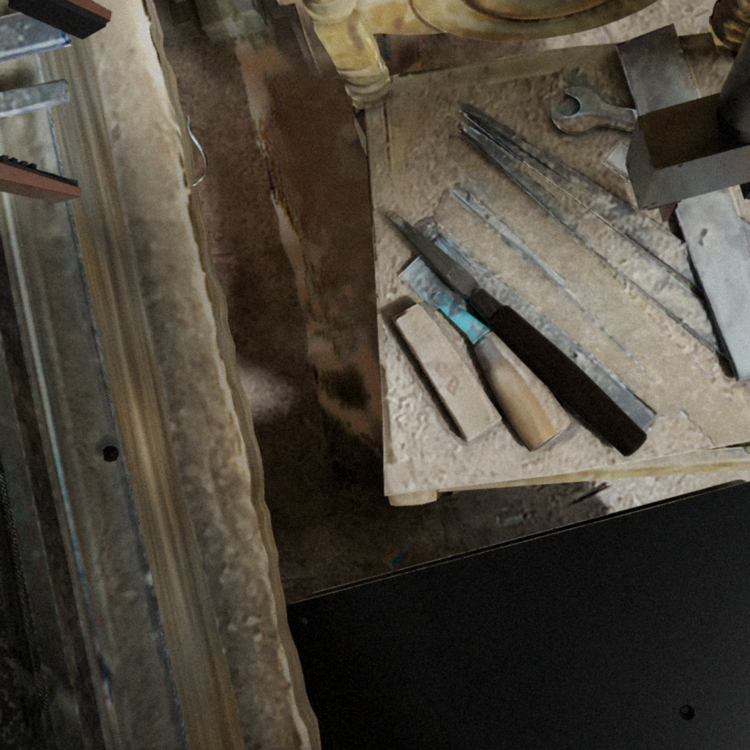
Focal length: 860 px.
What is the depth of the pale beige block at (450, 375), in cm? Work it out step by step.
Real span ≈ 13.3 cm
Edge pixels: (409, 307), (484, 431)
Span in the image = √((484 − 409)² + (431 − 307)²) = 145 px
Distance from the camera = focal length × real span / span in the image = 860 × 13.3 / 145 = 78.9 cm
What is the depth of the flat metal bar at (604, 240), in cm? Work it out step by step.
Real span ≈ 30.7 cm
Edge pixels: (462, 127), (717, 331)
Span in the image = √((717 − 462)² + (331 − 127)²) = 327 px
Distance from the camera = focal length × real span / span in the image = 860 × 30.7 / 327 = 80.7 cm
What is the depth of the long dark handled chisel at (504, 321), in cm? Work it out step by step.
Real span ≈ 31.5 cm
Edge pixels: (387, 210), (638, 448)
Span in the image = √((638 − 387)² + (448 − 210)²) = 346 px
Distance from the camera = focal length × real span / span in the image = 860 × 31.5 / 346 = 78.3 cm
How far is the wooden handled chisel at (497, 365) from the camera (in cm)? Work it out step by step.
Real span ≈ 21.3 cm
Edge pixels: (417, 257), (552, 439)
Span in the image = √((552 − 417)² + (439 − 257)²) = 227 px
Distance from the camera = focal length × real span / span in the image = 860 × 21.3 / 227 = 80.7 cm
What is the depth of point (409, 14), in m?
0.72
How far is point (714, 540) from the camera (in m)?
0.77
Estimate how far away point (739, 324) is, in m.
0.76
